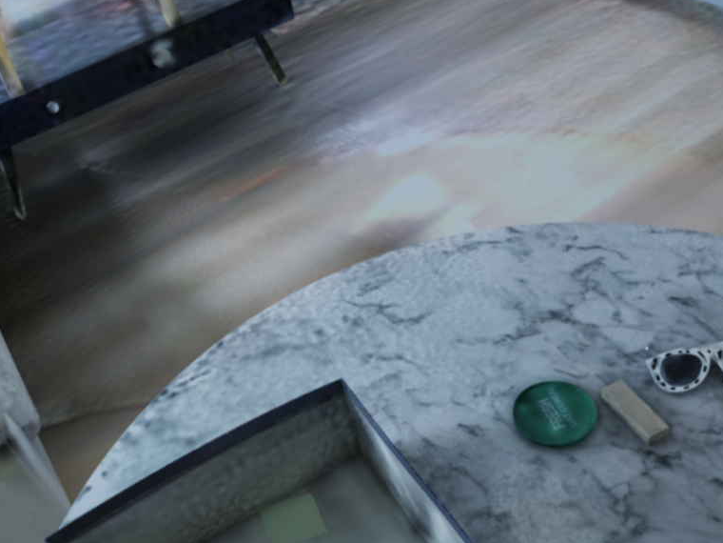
What's the length of the vector from the green lid at column 547, row 408 to the point at column 377, row 484?
A: 0.4 m
B: 0.2 m
=> B: 0.2 m
In this picture, how far from the camera is the green lid at column 547, row 408?
A: 2.4 m
B: 1.4 m
C: 0.5 m
D: 0.8 m
=> D: 0.8 m
The point at column 580, row 376 — depth?
A: 2.1 m
B: 0.9 m
C: 0.6 m
D: 1.4 m
=> B: 0.9 m
Could you estimate how far the point at column 576, row 157 is from the camera?
A: 2.5 m
B: 1.4 m
=> A: 2.5 m
Estimate depth: the point at column 504, row 185.
A: 4.6 m
B: 2.4 m
=> B: 2.4 m
Given the point at column 269, row 422 and the point at column 381, row 196, return the one farther from the camera.
A: the point at column 269, row 422
B: the point at column 381, row 196
=> B: the point at column 381, row 196
